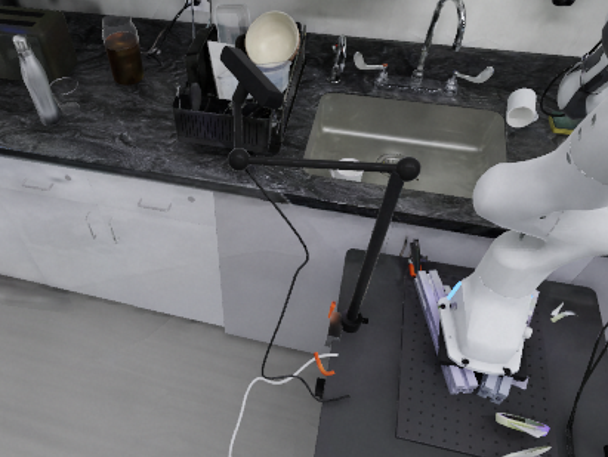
The depth of the silver bottle located at (x=45, y=96) is 1.35 meters.
The spot at (x=342, y=329) lies at roughly 1.17 meters from the camera.
Seen from the camera, the spot at (x=62, y=370) lies at a depth of 1.76 meters.
The estimated distance from the silver bottle located at (x=45, y=96) to the spot at (x=62, y=370) is 1.06 meters.
Weighing the spot at (x=372, y=216) against the spot at (x=79, y=40) for camera distance, the nearer is the spot at (x=372, y=216).
